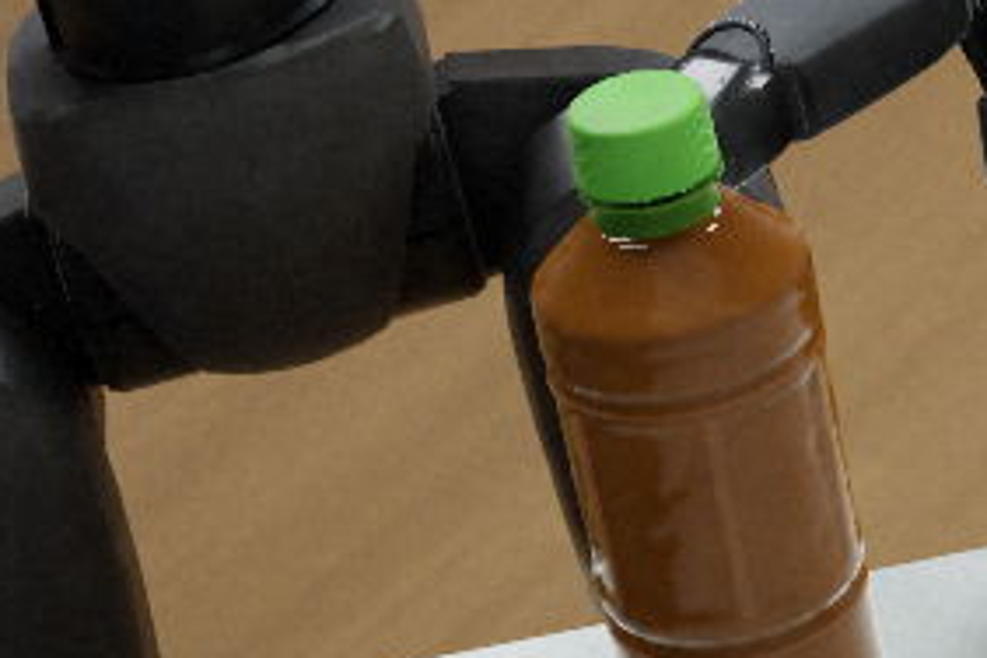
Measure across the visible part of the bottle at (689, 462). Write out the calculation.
Physical size ≈ 5.9 cm
Endpoints: (574, 486), (839, 432)
Size in pixels = sqrt((839 - 574)^2 + (486 - 432)^2) = 270 px
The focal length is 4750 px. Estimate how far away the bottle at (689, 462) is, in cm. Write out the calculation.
Depth = focal length * physical size / size in pixels = 4750 * 5.9 / 270 = 103.8 cm
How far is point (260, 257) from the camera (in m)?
1.49
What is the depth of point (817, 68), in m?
1.14
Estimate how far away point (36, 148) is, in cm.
147.4
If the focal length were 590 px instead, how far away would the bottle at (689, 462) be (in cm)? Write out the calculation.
Depth = focal length * physical size / size in pixels = 590 * 5.9 / 270 = 12.9 cm
